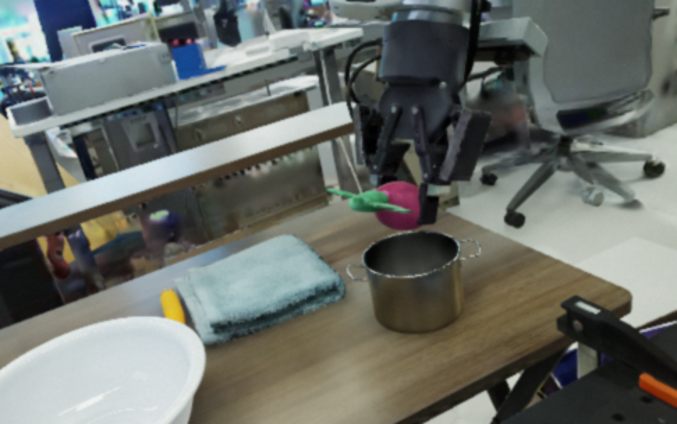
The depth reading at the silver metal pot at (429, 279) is 53.3 centimeters.
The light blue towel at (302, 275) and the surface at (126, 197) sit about 24.3 centimeters from each other.
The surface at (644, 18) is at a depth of 203.0 centimeters.
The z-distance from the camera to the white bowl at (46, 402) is 50.7 centimeters.
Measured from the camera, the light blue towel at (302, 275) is 65.7 centimeters away.
